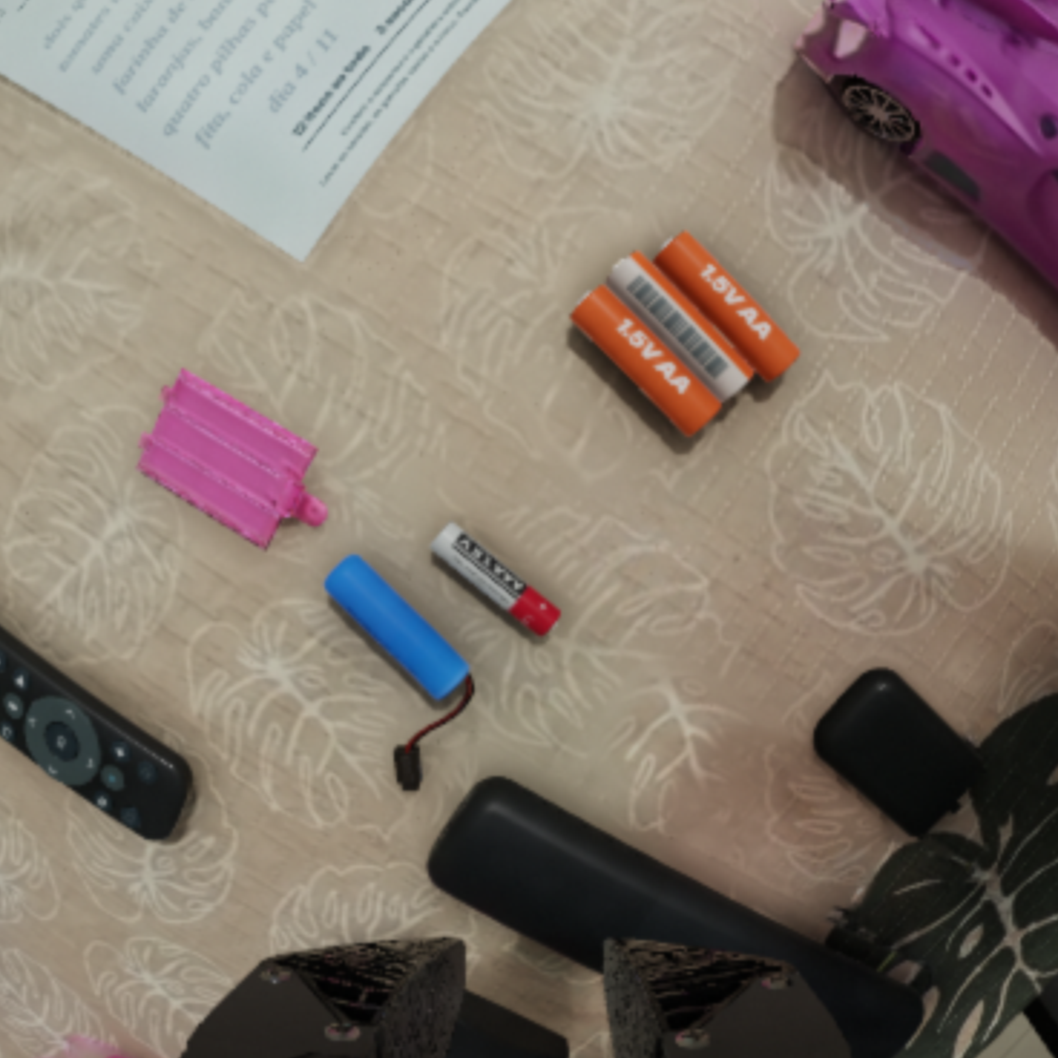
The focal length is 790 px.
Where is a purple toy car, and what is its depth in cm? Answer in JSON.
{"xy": [938, 76], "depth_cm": 16.6}
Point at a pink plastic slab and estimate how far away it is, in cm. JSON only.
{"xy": [257, 461], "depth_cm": 23.1}
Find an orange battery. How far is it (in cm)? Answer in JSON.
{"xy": [668, 300], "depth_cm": 21.0}
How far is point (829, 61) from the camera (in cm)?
18.6
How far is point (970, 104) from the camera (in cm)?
16.8
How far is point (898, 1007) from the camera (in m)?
0.258
